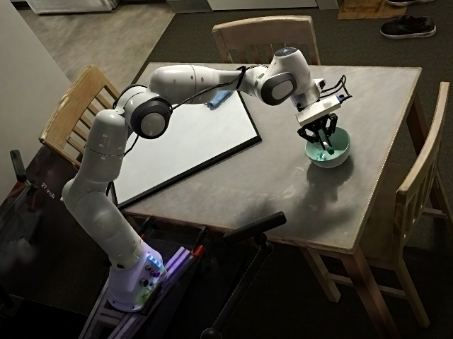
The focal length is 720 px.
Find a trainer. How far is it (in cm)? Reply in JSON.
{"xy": [411, 27], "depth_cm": 366.1}
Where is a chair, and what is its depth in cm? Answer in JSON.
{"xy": [399, 179], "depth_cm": 258.6}
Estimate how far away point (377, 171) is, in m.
2.250
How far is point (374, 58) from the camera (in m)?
3.714
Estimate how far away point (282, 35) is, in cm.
277.2
